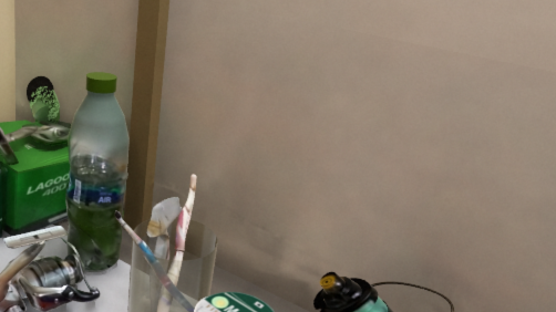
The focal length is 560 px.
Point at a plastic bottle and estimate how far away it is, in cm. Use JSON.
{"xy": [95, 167], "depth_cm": 57.6}
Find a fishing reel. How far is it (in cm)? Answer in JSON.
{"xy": [50, 274], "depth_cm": 55.7}
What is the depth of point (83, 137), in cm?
56.8
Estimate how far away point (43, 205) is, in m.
0.682
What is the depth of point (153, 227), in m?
0.531
